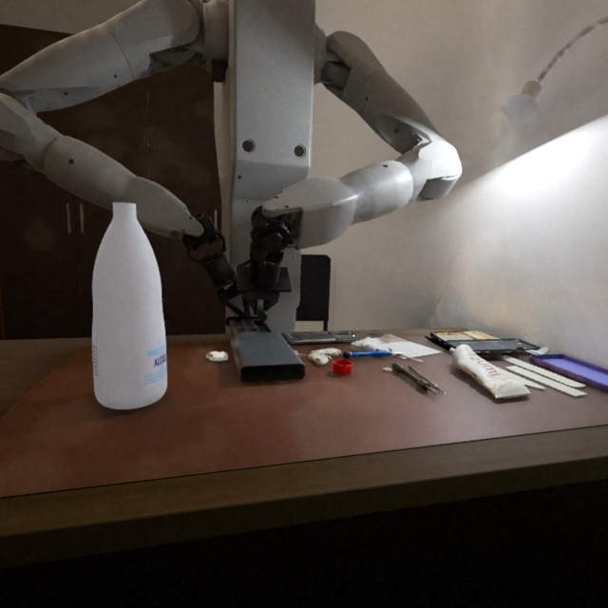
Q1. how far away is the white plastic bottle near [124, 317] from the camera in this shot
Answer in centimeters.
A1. about 45.4 cm

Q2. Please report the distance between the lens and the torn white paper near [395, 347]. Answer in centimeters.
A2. about 79.0 cm

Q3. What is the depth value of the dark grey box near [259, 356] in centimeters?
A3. about 61.5 cm

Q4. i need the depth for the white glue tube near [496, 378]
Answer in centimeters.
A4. about 57.4 cm

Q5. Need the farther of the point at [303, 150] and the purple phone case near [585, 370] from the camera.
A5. the point at [303, 150]

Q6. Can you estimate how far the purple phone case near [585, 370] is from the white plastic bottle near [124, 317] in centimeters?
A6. about 72.1 cm

